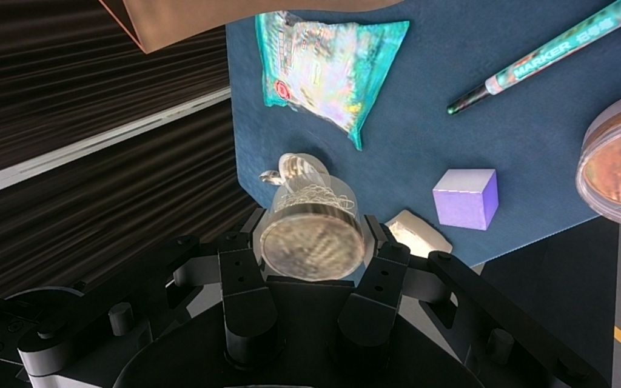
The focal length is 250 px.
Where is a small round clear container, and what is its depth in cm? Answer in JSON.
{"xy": [308, 188], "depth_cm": 13.9}
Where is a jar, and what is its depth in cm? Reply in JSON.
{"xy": [596, 129], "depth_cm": 18.4}
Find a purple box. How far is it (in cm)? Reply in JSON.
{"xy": [475, 210], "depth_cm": 26.7}
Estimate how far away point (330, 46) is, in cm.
30.3
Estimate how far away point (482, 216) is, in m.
0.266
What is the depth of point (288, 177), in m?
0.544
